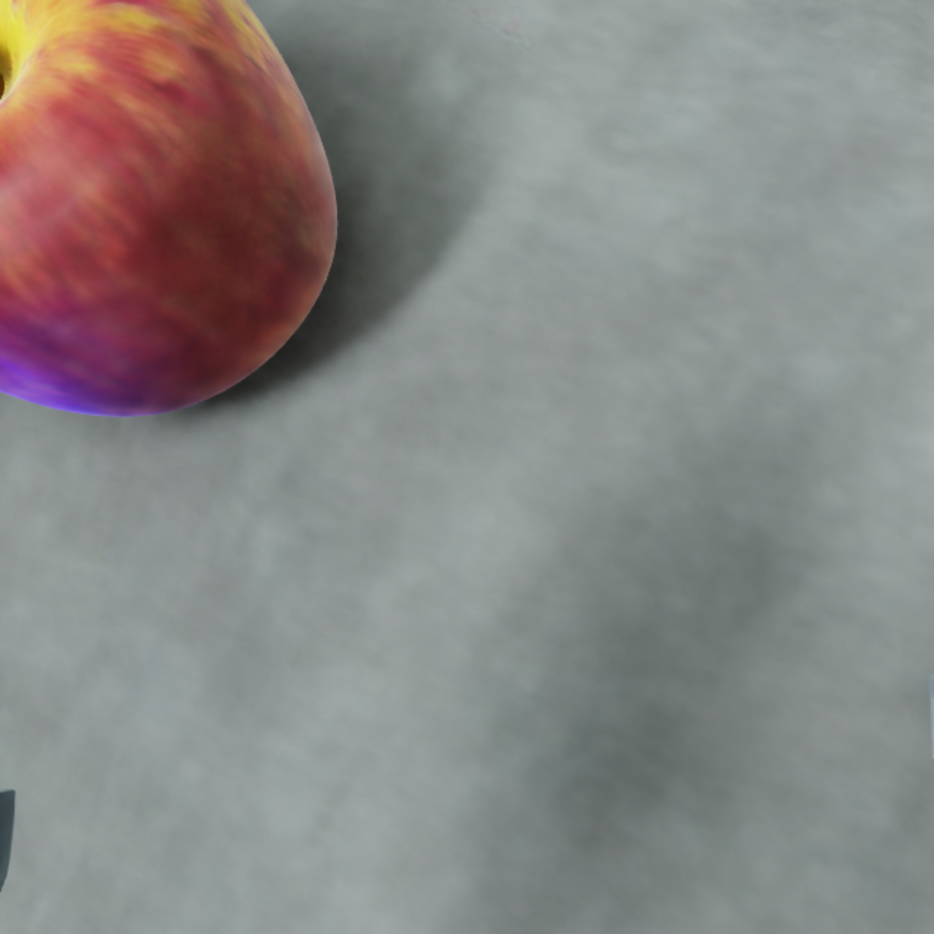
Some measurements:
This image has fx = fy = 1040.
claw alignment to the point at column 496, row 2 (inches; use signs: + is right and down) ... +0.2, -2.8
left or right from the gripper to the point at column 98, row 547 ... left
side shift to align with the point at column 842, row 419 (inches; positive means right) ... +2.3
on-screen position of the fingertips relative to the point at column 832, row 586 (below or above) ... below
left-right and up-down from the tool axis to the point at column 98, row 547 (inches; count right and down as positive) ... -2.5, +0.7
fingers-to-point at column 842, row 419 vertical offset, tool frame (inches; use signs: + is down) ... -0.3
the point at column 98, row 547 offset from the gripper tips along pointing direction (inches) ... 3.4
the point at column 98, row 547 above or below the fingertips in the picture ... above
